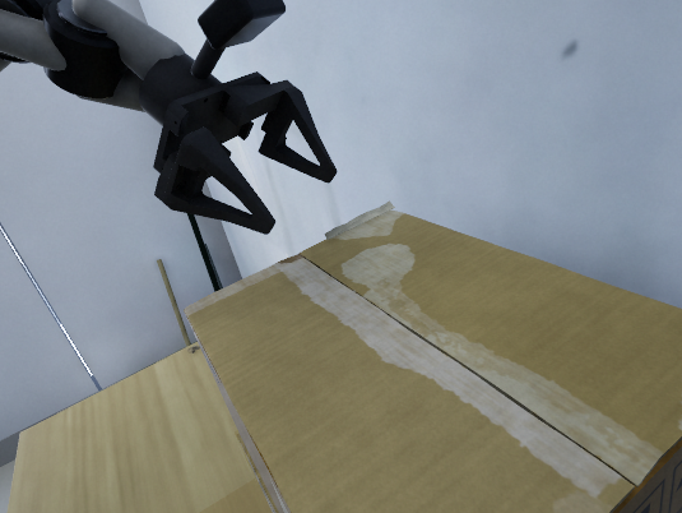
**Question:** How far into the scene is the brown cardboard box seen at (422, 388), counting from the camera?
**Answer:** 24.5 centimeters

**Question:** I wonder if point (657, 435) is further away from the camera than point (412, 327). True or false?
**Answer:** False

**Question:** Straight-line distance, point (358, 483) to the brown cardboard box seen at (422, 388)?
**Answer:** 6.3 centimeters

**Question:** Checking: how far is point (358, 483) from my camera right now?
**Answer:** 20.5 centimeters

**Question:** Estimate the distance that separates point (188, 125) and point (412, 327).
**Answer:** 21.1 centimeters

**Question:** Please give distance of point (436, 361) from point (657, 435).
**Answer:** 10.3 centimeters

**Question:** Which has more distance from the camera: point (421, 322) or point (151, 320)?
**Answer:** Point (151, 320)

